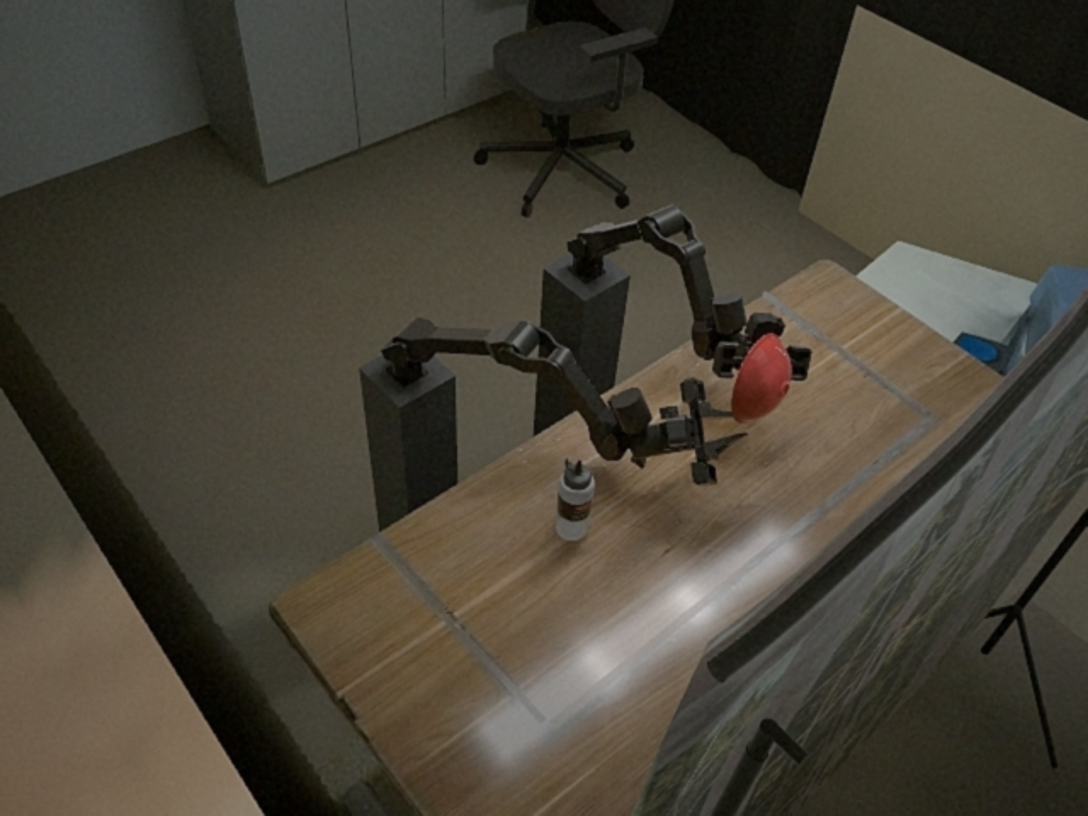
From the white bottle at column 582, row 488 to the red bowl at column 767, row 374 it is 0.4 m.
